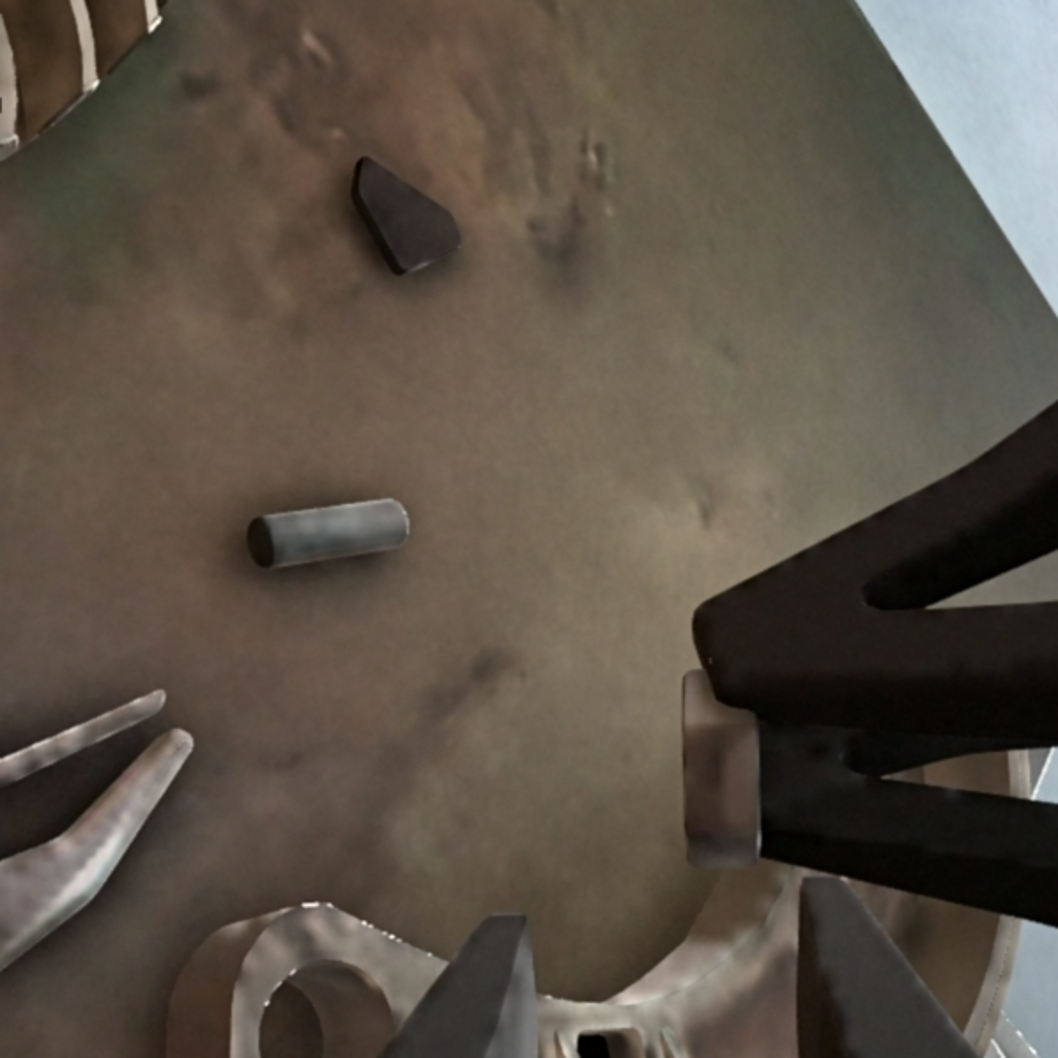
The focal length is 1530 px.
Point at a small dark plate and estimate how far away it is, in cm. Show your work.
Pixel: (432, 234)
Edge pixels: (375, 161), (432, 261)
Size in the image = sqrt((432 - 375)^2 + (261 - 161)^2) = 115 px
Physical size: about 2.4 cm
Distance from the camera = focal length * physical size / size in the image = 1530 * 2.4 / 115 = 31.9 cm
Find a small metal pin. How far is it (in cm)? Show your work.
Pixel: (370, 522)
Edge pixels: (248, 544), (408, 521)
Size in the image = sqrt((408 - 248)^2 + (544 - 521)^2) = 162 px
Physical size: about 3.2 cm
Distance from the camera = focal length * physical size / size in the image = 1530 * 3.2 / 162 = 30.2 cm
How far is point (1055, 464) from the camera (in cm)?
14.6
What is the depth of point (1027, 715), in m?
0.13
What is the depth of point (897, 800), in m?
0.14
